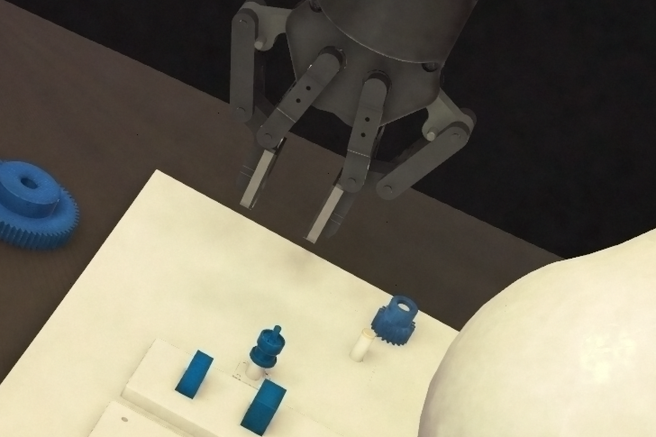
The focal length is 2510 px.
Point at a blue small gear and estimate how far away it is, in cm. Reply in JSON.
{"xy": [399, 321], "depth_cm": 134.0}
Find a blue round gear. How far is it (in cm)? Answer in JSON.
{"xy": [32, 212], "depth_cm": 127.8}
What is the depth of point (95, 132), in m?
1.40
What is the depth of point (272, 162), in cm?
128.3
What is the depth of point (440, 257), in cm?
145.6
